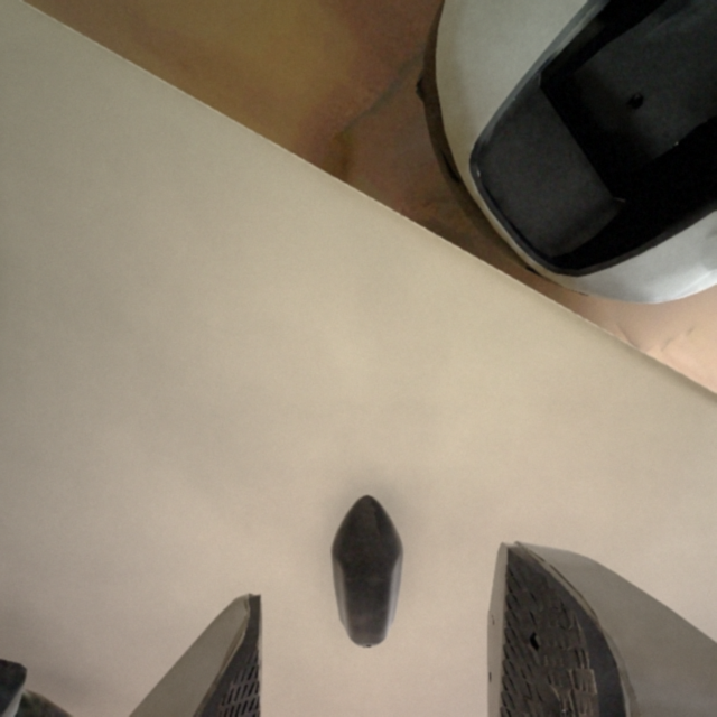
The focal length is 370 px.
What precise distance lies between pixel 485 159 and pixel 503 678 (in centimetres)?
64.8

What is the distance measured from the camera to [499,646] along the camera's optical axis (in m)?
0.066

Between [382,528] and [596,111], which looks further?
[596,111]

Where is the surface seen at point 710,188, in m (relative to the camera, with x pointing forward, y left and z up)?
(0.494, -0.473, 0.228)

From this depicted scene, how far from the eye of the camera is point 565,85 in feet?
1.796

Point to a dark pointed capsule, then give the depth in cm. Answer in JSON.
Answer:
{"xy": [361, 595], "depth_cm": 9.3}

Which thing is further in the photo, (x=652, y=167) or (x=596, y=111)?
(x=652, y=167)

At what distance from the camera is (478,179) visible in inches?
21.29

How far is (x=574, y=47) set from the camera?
1.981 feet

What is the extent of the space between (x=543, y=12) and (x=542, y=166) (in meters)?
0.205

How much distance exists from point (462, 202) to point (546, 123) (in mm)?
156

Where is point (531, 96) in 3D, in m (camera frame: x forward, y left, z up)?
(0.540, -0.254, 0.384)

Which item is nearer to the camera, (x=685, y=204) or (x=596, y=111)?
(x=685, y=204)

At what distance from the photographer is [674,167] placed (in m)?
0.571

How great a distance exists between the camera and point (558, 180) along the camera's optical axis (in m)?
0.584

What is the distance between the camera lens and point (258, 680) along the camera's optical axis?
2.51 inches

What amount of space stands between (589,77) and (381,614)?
70.7cm

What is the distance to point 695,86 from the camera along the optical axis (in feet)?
1.623
